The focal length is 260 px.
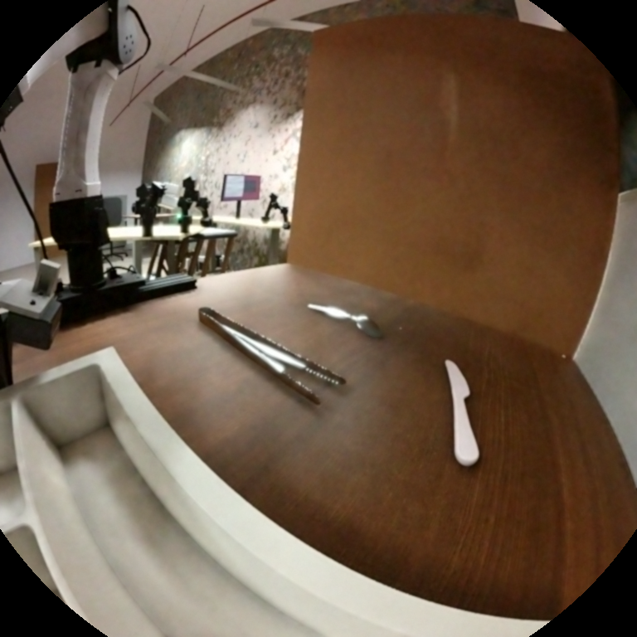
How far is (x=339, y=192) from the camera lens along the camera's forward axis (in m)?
0.61

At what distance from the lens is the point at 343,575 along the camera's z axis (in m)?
0.06

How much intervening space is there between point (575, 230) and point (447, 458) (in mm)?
525

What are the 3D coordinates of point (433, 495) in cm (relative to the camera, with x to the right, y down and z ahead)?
(8.0, 12.4, 14.2)

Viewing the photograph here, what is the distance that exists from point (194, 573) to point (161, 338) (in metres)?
0.27

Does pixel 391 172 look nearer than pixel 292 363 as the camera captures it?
No

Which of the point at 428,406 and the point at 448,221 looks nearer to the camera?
the point at 428,406

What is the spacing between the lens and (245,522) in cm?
8.0

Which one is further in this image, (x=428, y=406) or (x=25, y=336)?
(x=428, y=406)

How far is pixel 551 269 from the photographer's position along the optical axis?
384 millimetres

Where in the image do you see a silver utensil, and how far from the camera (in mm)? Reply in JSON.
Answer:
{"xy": [372, 332], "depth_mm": 372}

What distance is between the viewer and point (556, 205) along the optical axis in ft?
1.11

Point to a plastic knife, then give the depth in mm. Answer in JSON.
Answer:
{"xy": [464, 432], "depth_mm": 192}

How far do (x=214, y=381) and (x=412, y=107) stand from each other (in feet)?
2.15

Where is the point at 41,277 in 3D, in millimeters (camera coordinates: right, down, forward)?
(-222, -33, 125)

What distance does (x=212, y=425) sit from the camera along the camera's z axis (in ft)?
0.60

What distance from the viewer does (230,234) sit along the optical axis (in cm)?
187.1

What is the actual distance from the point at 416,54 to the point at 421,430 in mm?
752

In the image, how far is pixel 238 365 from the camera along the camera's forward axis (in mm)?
264
